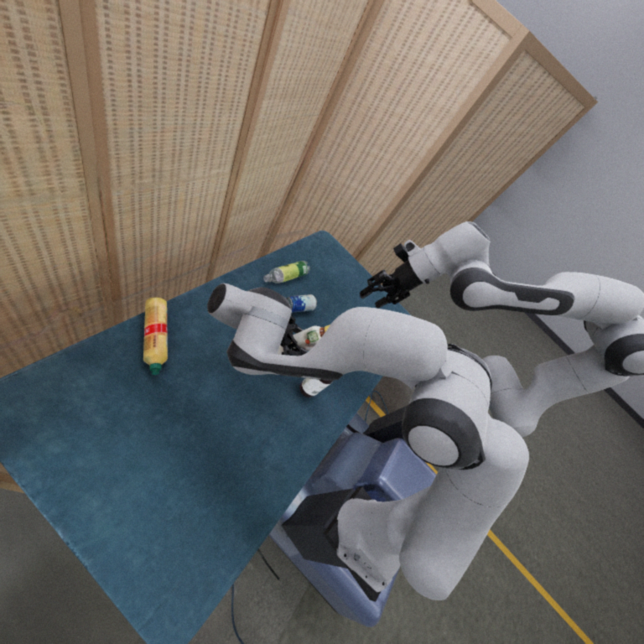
The yellow bottle at column 157, row 323 sits 85.4 centimeters from the camera.
The Euclidean distance from the point at column 342, row 46 to the yellow bottle at column 157, row 323 measures 121.6 centimeters.
Looking through the camera, the point at column 415, row 193 is about 143.2 centimeters away.
Straight-line distance, the point at column 71, row 479 to the point at column 234, row 501: 36.4 centimeters.
In this photo, of the point at column 374, row 205 and the point at column 513, row 422, the more distant one is the point at column 374, row 205.
The estimated distance from the point at column 374, row 205 to the point at column 513, row 422 is 114.2 centimeters.
